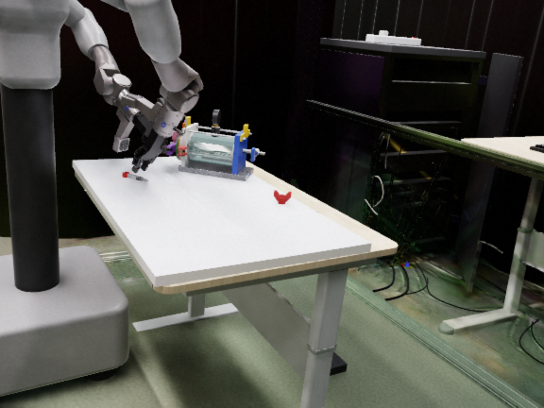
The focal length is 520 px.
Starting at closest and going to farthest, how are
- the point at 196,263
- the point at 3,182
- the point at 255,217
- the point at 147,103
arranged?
1. the point at 196,263
2. the point at 255,217
3. the point at 147,103
4. the point at 3,182

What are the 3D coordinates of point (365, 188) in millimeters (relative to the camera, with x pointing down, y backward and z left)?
(-73, -2448, -435)

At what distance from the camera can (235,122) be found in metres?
2.789

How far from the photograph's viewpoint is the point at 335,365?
1721 millimetres

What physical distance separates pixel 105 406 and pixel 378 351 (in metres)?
0.960

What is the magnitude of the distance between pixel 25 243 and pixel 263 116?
1.689 metres

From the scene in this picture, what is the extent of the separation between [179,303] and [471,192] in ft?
4.981

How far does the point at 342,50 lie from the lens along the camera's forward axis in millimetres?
2462

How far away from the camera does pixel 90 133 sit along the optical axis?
2389 millimetres

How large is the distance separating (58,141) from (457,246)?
2.071m

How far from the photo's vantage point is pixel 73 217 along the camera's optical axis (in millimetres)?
2481

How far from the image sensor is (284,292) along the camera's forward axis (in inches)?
88.42

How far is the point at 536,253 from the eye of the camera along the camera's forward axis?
2.121 meters

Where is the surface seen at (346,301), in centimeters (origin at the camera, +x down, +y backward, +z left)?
(41.5, -223.0, -31.3)

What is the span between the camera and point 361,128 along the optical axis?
7.947 feet

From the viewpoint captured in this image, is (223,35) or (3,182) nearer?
(3,182)

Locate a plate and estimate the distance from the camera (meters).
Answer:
[241,155], 1.556 meters

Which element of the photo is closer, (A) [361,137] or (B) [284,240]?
(B) [284,240]
